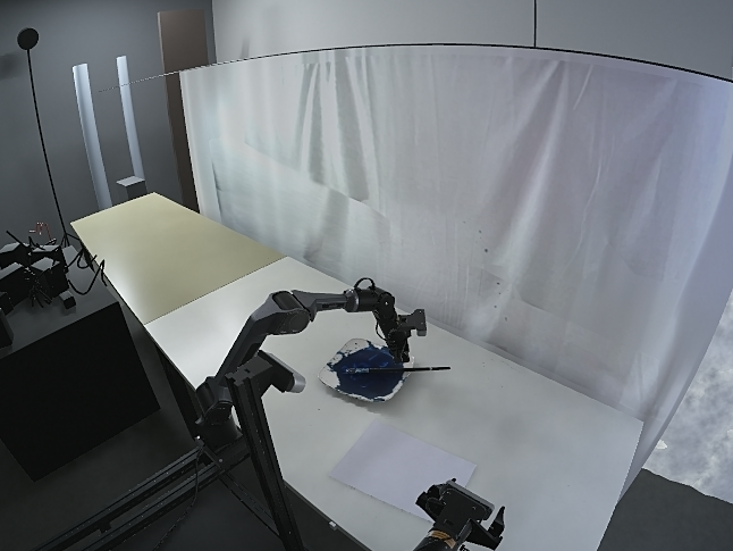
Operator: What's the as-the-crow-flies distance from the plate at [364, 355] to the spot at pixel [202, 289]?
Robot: ~2.7ft
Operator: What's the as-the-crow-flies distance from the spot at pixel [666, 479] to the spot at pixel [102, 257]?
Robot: ~10.2ft
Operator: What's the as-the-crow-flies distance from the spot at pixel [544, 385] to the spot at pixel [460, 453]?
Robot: ~1.2ft
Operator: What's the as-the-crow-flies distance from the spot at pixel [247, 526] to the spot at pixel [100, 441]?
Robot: ~4.7ft
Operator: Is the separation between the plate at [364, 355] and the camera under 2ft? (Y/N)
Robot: N
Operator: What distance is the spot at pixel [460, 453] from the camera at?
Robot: ~3.2ft
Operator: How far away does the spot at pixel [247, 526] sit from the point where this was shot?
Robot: ~2.7ft
